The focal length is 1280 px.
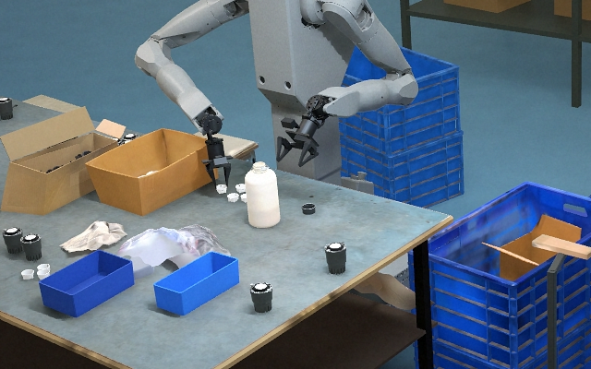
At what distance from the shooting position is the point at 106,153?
14.679ft

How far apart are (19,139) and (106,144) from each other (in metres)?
0.32

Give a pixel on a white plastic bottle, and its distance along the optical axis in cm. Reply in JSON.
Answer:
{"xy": [266, 184], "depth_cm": 407.2}

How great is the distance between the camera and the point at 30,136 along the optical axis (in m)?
4.46

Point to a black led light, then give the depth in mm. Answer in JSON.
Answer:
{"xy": [340, 252], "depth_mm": 3762}

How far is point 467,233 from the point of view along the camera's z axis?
458.1 centimetres

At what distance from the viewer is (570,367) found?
4490mm

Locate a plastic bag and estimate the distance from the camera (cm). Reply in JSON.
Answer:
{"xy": [146, 254], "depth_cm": 387.9}

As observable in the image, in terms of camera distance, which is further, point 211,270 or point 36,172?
point 36,172

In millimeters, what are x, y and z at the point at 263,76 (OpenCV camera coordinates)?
(-110, -373, 4414)

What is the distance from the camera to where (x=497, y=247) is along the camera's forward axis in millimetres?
4654

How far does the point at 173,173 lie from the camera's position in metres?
4.34

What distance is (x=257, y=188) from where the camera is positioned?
4.07 m

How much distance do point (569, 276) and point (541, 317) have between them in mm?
193

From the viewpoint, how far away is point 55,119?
4519 millimetres

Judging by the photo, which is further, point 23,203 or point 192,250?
point 23,203

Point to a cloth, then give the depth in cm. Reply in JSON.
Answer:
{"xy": [92, 238], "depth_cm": 411.7}

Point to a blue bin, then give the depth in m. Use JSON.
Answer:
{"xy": [171, 298], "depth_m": 3.646}

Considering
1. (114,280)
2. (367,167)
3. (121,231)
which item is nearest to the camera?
(114,280)

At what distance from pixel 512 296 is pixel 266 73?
3.695ft

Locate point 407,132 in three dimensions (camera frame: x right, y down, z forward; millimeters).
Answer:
(518, -241, 5925)

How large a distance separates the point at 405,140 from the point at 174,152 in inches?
62.27

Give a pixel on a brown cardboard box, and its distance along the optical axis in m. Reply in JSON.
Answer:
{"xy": [51, 183], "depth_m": 4.360}
